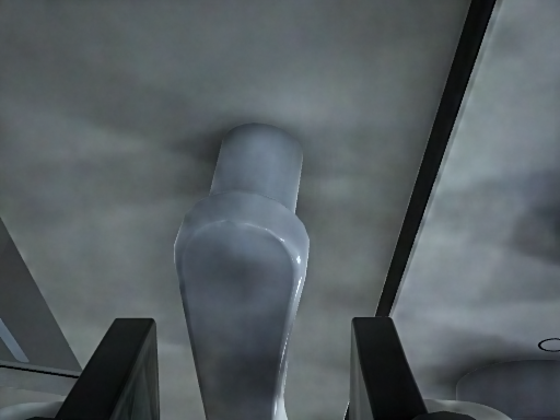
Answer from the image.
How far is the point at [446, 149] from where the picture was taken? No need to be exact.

10 centimetres

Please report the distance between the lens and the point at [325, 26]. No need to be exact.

9 centimetres

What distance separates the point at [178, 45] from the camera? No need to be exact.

9 centimetres

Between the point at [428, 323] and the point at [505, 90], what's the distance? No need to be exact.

7 centimetres

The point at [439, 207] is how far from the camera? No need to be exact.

11 centimetres

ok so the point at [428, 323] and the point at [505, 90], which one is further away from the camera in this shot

The point at [428, 323]

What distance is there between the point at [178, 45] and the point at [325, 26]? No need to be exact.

2 centimetres

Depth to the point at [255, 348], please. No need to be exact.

10 centimetres

